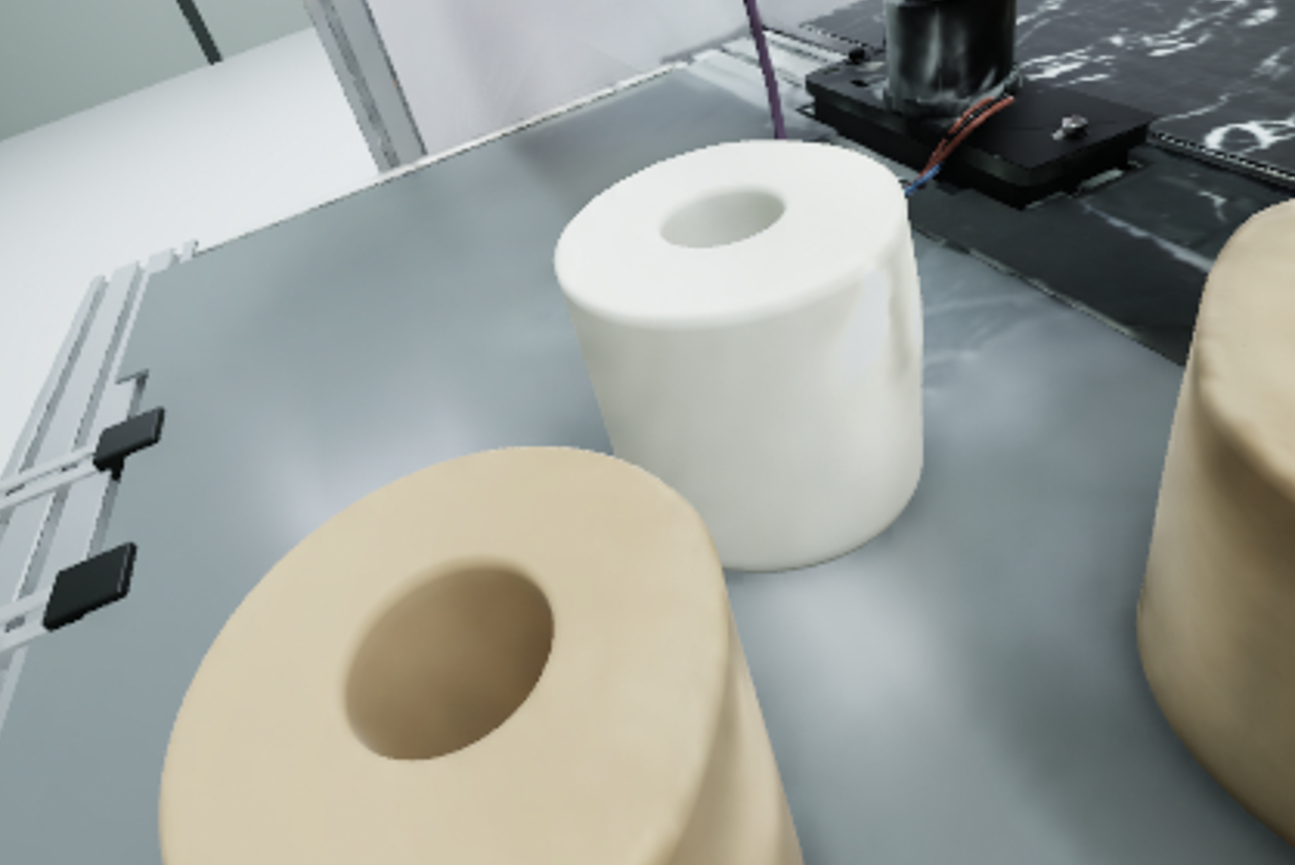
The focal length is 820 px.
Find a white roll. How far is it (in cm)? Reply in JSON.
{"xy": [738, 265], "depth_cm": 21.9}
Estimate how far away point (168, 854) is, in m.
0.128
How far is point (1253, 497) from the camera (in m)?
0.137
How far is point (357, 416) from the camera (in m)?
0.399
